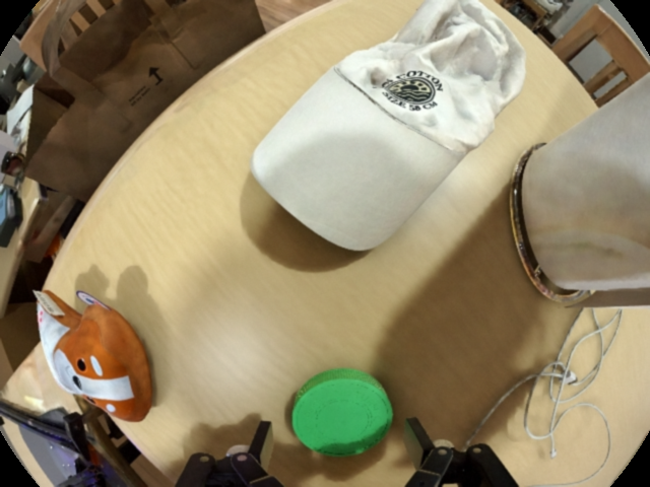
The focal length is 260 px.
Say the depth of the white charging cable near (567, 375).
151 millimetres
Report the depth value at the green round lid near (355, 421).
147 millimetres
Is the white cap near (339, 132) less than 200 millimetres from the camera?
Yep
Could you tell me how far apart pixel (349, 342) and the white paper towel roll near (566, 202) really are?
181 millimetres
What depth does the camera see the white paper towel roll near (566, 202) at?
118 millimetres
Camera-to-pixel (286, 442) range?
162 millimetres
I'd like to know the distance between the white charging cable near (567, 375) and the white cap near (339, 132).
301 millimetres
how far the plush toy near (105, 350) from the green round lid near (355, 421)
181 millimetres
